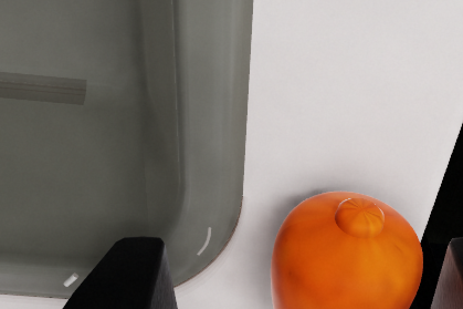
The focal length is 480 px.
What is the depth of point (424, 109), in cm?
10.1
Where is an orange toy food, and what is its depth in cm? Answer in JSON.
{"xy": [343, 270], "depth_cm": 8.9}
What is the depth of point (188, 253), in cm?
12.1
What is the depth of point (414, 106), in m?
0.101
